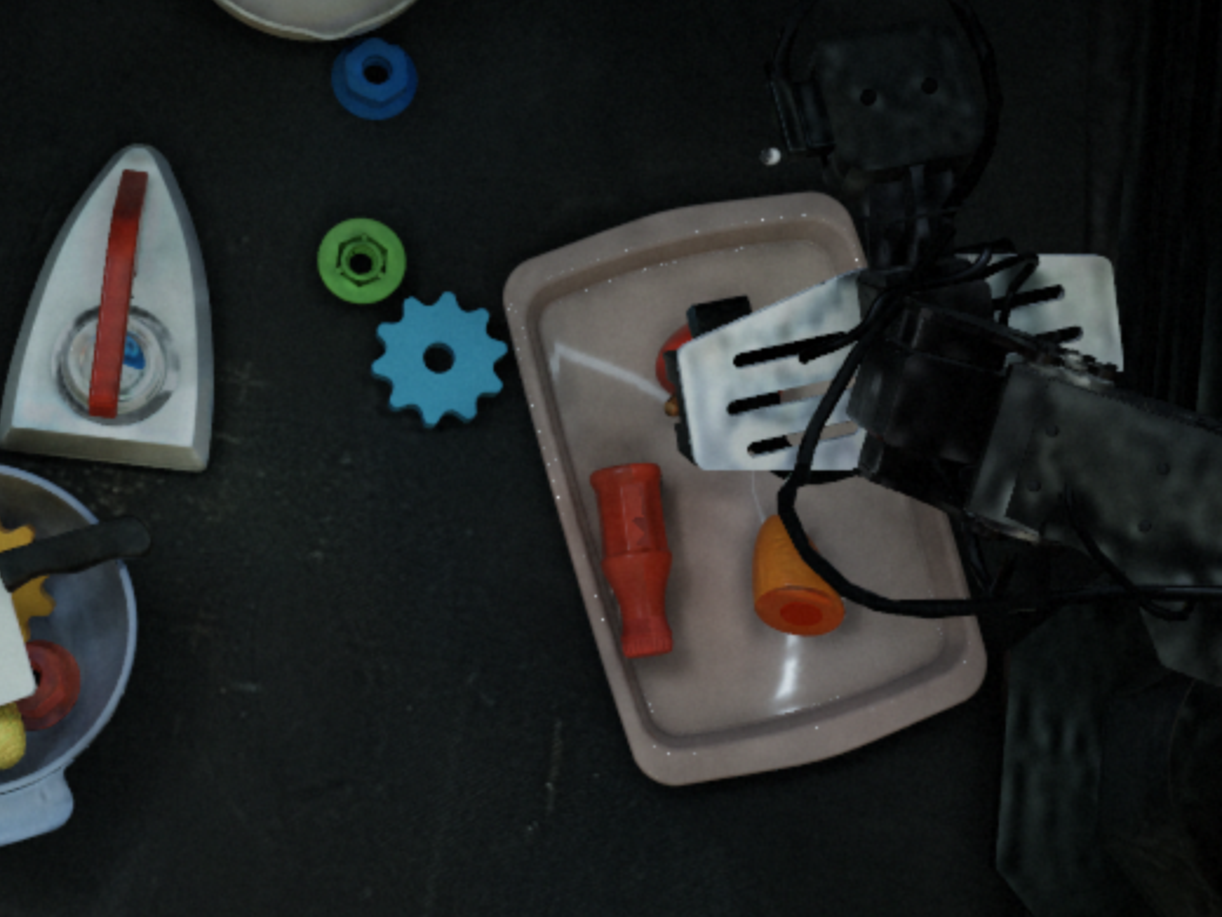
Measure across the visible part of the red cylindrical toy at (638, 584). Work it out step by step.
Actual size ≈ 7.4 cm
Opposite edges: (624, 465), (647, 655)
Apparent size = √((647 - 624)² + (655 - 465)²) = 191 px
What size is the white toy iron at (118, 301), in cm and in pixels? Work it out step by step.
Actual size ≈ 12.3 cm
Opposite edges: (101, 460), (137, 143)
Apparent size = √((137 - 101)² + (460 - 143)²) = 319 px
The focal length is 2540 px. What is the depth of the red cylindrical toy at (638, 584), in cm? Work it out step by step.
Distance = focal length × actual size / apparent size = 2540 × 7.4 / 191 = 98.4 cm
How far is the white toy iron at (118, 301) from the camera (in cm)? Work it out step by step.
Distance = focal length × actual size / apparent size = 2540 × 12.3 / 319 = 97.9 cm
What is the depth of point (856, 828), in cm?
100.3
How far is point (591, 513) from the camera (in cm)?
100.6
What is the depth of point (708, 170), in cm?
104.5
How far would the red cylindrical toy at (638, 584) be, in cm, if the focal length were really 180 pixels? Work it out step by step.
Distance = focal length × actual size / apparent size = 180 × 7.4 / 191 = 7.0 cm
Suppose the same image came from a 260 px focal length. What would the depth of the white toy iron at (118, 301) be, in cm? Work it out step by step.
Distance = focal length × actual size / apparent size = 260 × 12.3 / 319 = 10.0 cm
